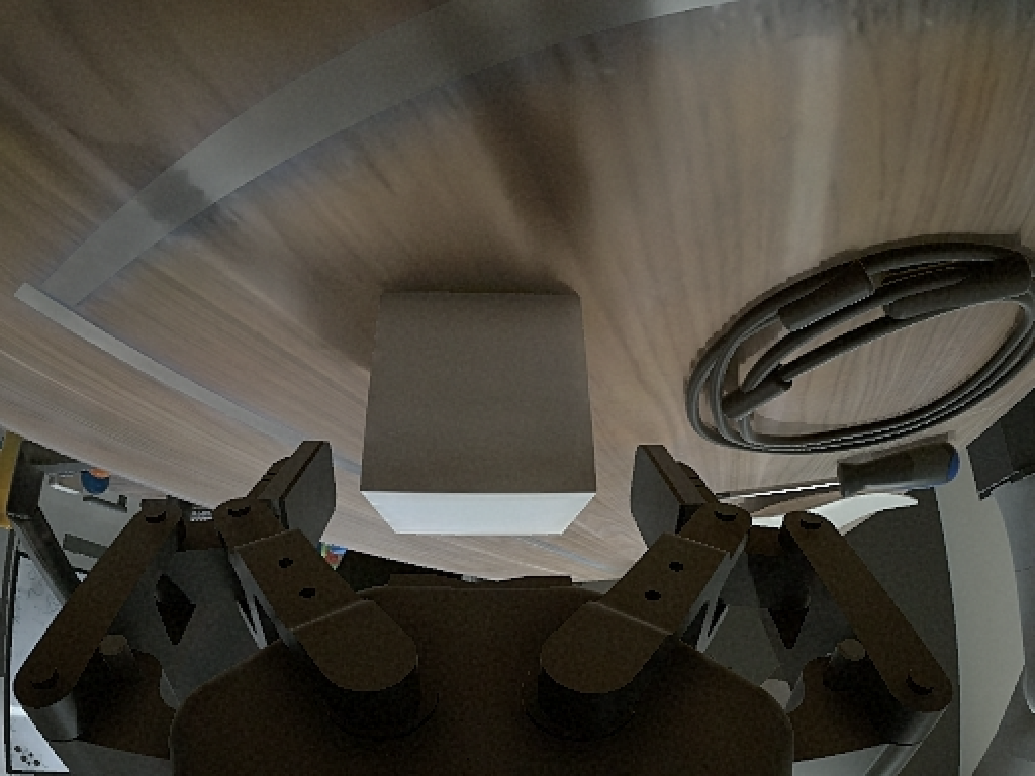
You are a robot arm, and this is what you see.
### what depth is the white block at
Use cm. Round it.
15 cm

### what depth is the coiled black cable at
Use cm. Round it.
15 cm

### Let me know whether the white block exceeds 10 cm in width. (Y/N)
N

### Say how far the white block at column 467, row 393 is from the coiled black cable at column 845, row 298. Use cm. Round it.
12 cm

